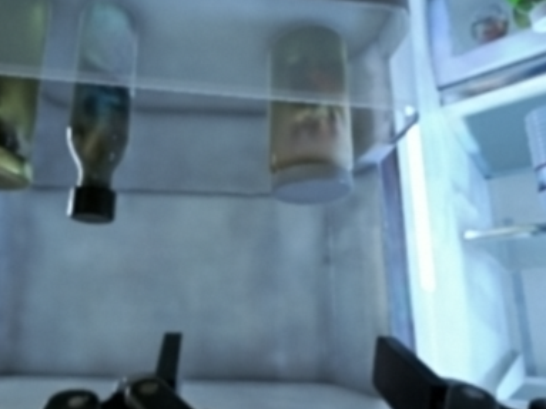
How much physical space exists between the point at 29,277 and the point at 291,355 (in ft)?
0.901

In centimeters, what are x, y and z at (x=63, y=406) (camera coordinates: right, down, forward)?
(-5.3, 5.2, 8.8)

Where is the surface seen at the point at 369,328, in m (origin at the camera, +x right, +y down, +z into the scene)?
(0.078, 0.104, 0.337)

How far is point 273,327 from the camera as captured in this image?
38.9 cm

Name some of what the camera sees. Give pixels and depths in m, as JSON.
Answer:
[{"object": "dark bottle", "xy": [94, 126], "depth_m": 0.246}]

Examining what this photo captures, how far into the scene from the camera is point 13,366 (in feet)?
1.057

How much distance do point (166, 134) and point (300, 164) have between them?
19.3 centimetres

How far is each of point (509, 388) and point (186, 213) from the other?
0.616 metres

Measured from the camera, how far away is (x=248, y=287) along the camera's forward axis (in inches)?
15.56

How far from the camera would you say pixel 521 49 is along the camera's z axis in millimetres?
636

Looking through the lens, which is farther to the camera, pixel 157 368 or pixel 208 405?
pixel 208 405

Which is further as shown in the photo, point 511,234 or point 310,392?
point 511,234

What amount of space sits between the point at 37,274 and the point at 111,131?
0.202 metres

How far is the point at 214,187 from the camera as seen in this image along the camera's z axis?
16.34 inches

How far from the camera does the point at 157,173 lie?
0.407m

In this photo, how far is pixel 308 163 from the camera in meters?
0.293

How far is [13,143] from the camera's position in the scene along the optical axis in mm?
219

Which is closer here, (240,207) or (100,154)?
(100,154)
